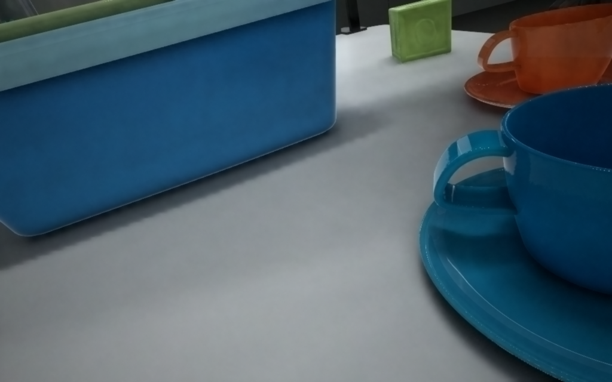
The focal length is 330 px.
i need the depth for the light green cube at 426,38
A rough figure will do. 0.36 m
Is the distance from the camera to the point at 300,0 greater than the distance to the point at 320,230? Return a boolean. True
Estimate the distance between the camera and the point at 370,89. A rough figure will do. 0.32 m
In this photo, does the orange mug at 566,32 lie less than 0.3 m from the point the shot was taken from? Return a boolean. True
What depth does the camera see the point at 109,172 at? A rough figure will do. 0.19 m
